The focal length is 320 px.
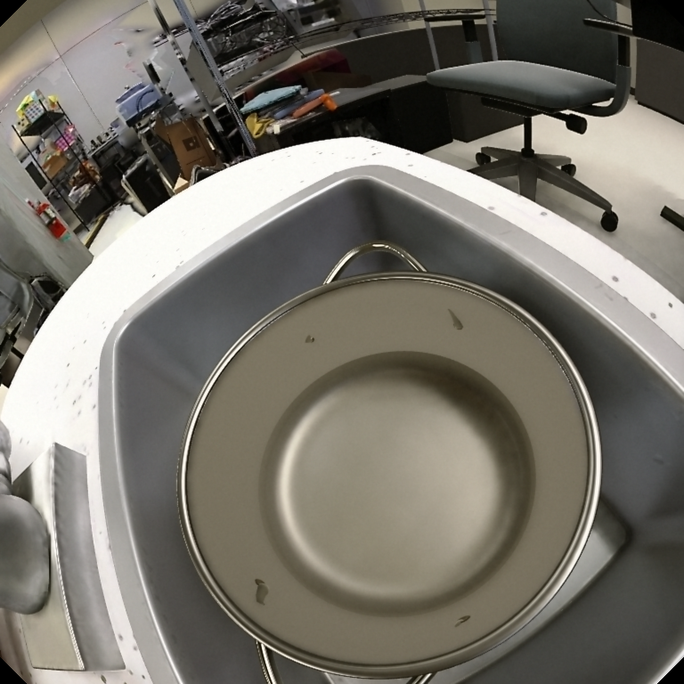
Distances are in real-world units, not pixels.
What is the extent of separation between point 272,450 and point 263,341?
5.7cm

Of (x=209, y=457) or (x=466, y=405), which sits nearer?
(x=209, y=457)

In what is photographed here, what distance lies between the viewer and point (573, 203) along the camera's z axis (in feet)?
2.91

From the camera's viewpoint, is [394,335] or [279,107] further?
[279,107]

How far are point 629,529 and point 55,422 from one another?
286 mm

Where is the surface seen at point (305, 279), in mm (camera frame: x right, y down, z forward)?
(-21, -37, 184)

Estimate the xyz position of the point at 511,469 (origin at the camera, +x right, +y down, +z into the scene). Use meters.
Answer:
(0.072, 0.054, 0.115)

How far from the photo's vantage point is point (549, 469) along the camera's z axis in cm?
8.7

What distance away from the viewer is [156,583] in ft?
0.22

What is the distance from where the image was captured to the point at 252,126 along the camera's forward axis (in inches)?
29.93

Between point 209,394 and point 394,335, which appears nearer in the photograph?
point 209,394

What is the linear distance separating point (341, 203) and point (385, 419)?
0.383ft

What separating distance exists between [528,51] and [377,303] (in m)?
1.29

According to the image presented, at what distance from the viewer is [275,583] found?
8.9cm

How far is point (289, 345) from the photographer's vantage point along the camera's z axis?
5.21 inches

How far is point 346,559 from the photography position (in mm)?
114

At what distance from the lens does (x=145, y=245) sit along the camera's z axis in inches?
8.18
